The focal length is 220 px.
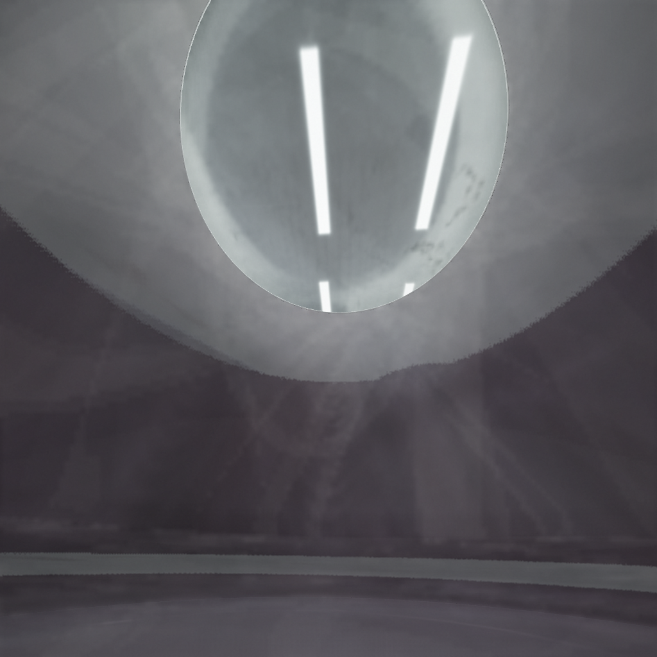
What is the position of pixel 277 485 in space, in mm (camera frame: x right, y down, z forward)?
(-12, 38, 53)

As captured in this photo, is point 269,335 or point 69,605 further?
point 269,335

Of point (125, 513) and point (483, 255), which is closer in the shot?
point (125, 513)

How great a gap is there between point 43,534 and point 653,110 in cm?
10.1

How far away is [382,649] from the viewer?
0.058 feet

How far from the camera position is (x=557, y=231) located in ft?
0.15

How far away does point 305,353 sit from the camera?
3.10 inches

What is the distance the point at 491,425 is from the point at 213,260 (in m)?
0.09

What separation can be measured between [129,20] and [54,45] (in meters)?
0.01

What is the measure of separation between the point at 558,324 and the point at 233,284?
3.39 inches

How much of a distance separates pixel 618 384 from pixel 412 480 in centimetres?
4.3

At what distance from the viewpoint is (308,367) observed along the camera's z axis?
7.6cm

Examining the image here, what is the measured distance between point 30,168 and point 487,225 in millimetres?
93

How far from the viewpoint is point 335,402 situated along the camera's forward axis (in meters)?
0.07

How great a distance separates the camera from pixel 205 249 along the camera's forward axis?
0.223ft

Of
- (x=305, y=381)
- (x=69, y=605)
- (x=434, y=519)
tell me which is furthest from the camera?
(x=305, y=381)

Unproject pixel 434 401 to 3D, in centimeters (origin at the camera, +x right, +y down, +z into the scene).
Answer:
(2.9, 2.0, 6.1)

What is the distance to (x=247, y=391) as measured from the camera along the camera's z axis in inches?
2.46

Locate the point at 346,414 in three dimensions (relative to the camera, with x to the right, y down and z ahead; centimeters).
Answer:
(0.5, 2.6, 6.7)

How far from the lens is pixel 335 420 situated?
0.215 feet

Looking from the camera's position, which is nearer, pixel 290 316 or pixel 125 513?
pixel 125 513

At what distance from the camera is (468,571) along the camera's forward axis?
4.1 centimetres

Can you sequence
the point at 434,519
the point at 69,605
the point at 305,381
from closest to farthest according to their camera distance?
the point at 69,605, the point at 434,519, the point at 305,381
